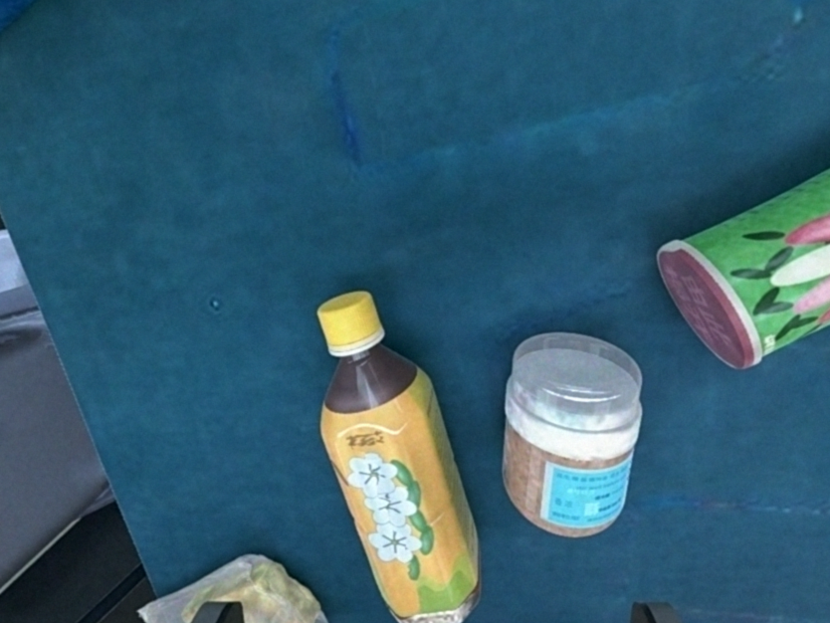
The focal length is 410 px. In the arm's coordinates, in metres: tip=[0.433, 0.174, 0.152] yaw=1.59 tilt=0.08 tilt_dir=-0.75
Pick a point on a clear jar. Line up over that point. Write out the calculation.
Clear jar: at (540, 482)
Going straight down, the gripper lands at: (460, 320)
Gap right in the picture ≈ 0.044 m
Gap up in the picture ≈ -0.059 m
Picture right, in the arm's axes = (cos(yaw), sin(yaw)) = (cos(1.59), sin(1.59)) = (-0.019, 1.000)
Picture up, in the arm's axes = (-sin(yaw), cos(yaw)) = (-1.000, -0.019)
Move = gap right · picture right + gap up · picture up = 0.044 · (-0.019, 1.000) + (-0.059) · (-1.000, -0.019) = (0.058, 0.045) m
Goal = tip + move = (0.433, 0.174) + (0.058, 0.045) = (0.491, 0.219) m
Distance to move = √(0.058² + 0.045²) = 0.073 m
Lined up to begin with (within 0.02 m)? 0.073 ≥ 0.02, so no
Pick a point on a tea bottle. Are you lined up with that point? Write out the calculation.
Tea bottle: at (390, 399)
Going straight down, the gripper lands at: (460, 320)
Gap right in the picture ≈ -0.034 m
Gap up in the picture ≈ -0.022 m
Picture right, in the arm's axes = (cos(yaw), sin(yaw)) = (cos(1.59), sin(1.59)) = (-0.019, 1.000)
Picture up, in the arm's axes = (-sin(yaw), cos(yaw)) = (-1.000, -0.019)
Move = gap right · picture right + gap up · picture up = -0.034 · (-0.019, 1.000) + (-0.022) · (-1.000, -0.019) = (0.023, -0.034) m
Goal = tip + move = (0.433, 0.174) + (0.023, -0.034) = (0.456, 0.140) m
Distance to move = √(0.023² + (-0.034)²) = 0.041 m
Lined up (within 0.02 m)? 0.041 ≥ 0.02, so no
